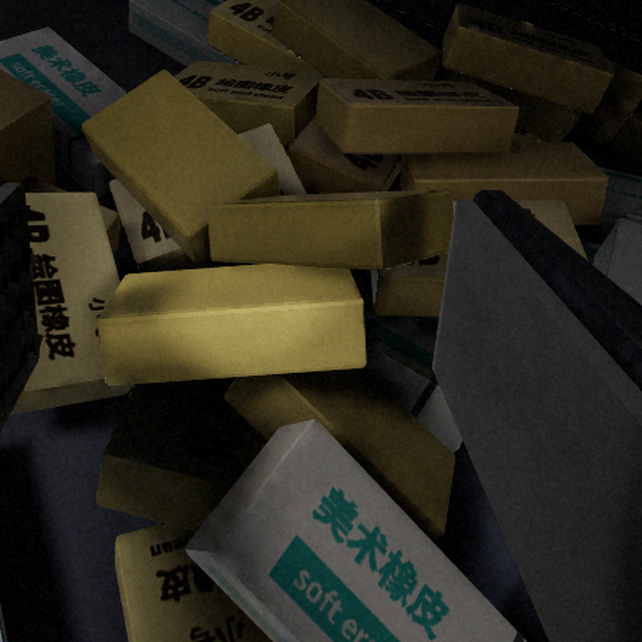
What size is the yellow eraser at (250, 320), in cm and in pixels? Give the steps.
True span ≈ 3.7 cm
Opposite edges: (97, 331), (363, 312)
Span in pixels = √((363 - 97)² + (331 - 312)²) = 267 px
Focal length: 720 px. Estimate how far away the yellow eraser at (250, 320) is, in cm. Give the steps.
Distance = focal length × true span / span in pixels = 720 × 3.7 / 267 = 10.0 cm
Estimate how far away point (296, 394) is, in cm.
10.6
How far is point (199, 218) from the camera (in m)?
0.131
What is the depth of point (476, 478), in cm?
13.1
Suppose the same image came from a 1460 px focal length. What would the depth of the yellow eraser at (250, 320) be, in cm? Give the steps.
Distance = focal length × true span / span in pixels = 1460 × 3.7 / 267 = 20.2 cm
